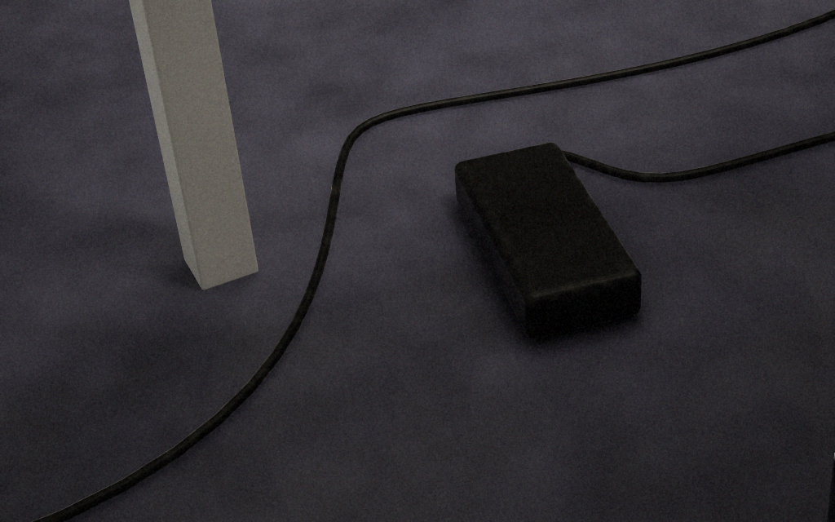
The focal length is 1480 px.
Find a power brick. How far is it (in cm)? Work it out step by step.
Location: (532, 210)
Edges: (491, 267), (600, 211)
Apparent span = sqrt((600 - 491)^2 + (267 - 211)^2) = 123 px
True span ≈ 7.8 cm
Distance = focal length * true span / apparent span = 1480 * 7.8 / 123 = 93.9 cm
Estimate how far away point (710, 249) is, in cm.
96.2
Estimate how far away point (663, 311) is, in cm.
91.7
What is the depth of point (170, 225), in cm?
102.8
